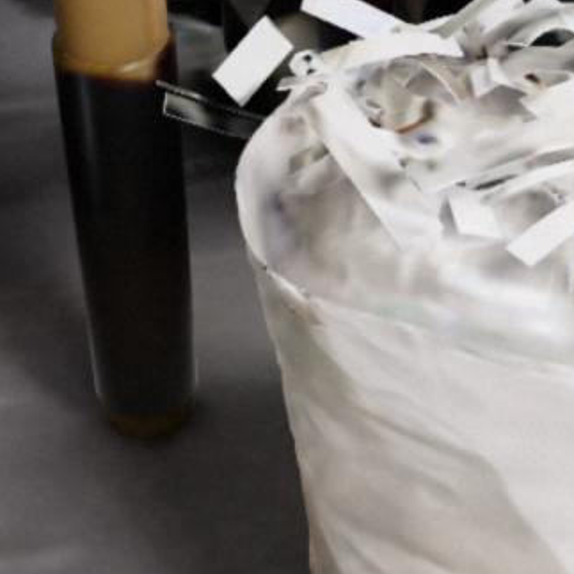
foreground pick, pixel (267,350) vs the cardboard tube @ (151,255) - the cardboard tube @ (151,255)
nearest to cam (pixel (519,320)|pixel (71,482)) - pixel (519,320)
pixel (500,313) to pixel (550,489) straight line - 0.10 m
